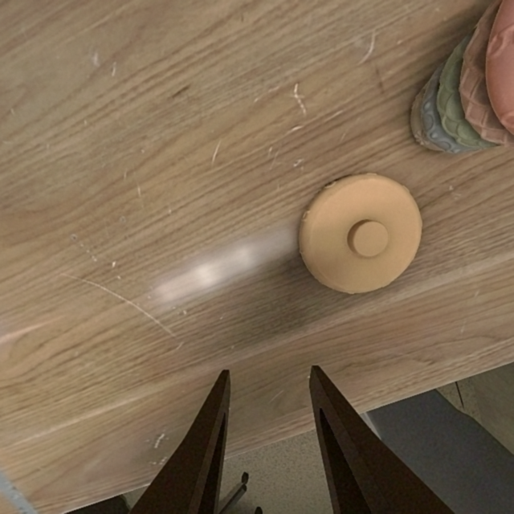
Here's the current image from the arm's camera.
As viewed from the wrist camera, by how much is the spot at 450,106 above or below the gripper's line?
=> up by 12.3 cm
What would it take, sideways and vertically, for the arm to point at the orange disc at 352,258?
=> right by 6.7 cm, up by 3.0 cm
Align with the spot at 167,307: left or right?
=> left
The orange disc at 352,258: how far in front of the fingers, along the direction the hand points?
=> 7.2 cm
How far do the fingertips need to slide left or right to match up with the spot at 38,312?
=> left by 20.6 cm
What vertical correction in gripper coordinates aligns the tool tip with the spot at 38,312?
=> down by 2.7 cm
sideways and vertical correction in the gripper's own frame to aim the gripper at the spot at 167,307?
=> left by 8.8 cm, down by 2.2 cm
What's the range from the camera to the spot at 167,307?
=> 17.2 cm
